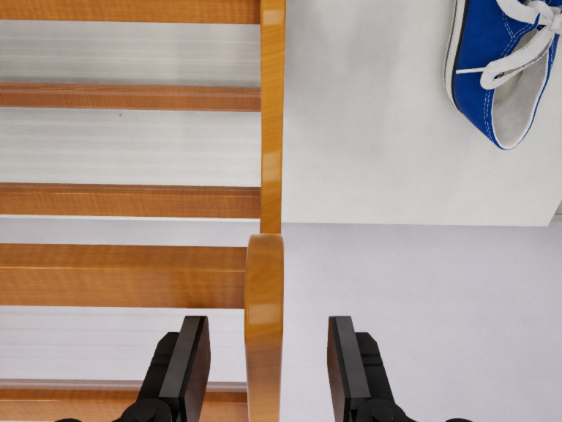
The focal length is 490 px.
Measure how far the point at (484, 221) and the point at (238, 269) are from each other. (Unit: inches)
Roughly 17.9 in.
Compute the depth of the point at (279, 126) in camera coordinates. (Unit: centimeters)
24.9 cm.
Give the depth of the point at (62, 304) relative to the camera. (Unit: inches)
I'd say 6.1 in.
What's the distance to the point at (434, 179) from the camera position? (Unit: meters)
Roughly 0.494 m from the viewpoint.
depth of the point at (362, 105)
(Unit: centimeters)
Maybe 43.8 cm.
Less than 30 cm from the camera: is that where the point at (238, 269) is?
yes
